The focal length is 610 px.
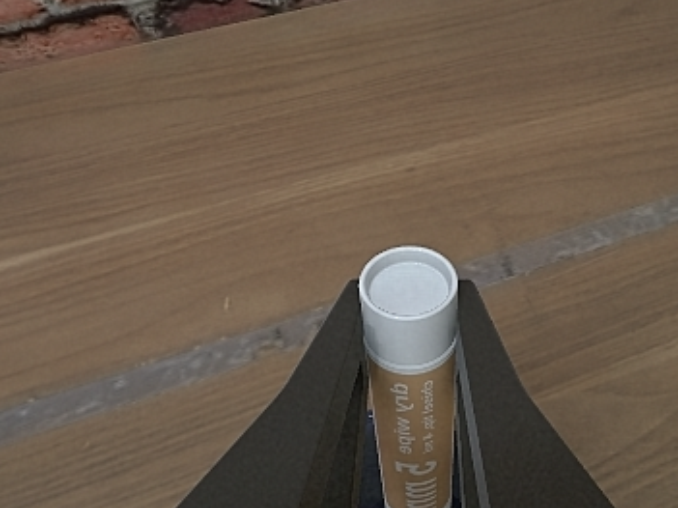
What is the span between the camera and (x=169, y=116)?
0.432 metres

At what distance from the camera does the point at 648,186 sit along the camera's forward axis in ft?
1.154

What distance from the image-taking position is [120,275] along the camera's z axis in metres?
0.368

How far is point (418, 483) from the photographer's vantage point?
14.0 cm

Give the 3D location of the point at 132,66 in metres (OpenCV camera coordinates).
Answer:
(-0.146, -0.136, 0.464)

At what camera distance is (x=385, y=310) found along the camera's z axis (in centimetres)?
10.4

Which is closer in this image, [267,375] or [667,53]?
[267,375]

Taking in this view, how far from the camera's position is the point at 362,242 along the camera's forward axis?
358 millimetres

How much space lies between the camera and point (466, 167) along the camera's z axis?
1.239 ft

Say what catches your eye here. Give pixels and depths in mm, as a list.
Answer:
- orange marker (420, 294): 106 mm

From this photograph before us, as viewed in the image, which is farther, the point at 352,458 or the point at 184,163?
the point at 184,163

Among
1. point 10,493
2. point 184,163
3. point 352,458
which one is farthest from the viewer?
point 184,163

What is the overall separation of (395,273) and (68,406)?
272mm

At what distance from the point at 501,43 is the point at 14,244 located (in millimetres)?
344

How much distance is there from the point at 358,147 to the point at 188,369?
169 millimetres

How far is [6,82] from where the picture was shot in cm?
46.9

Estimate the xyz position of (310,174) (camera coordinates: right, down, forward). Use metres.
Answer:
(-0.016, -0.050, 0.390)

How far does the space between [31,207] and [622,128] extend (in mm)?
376
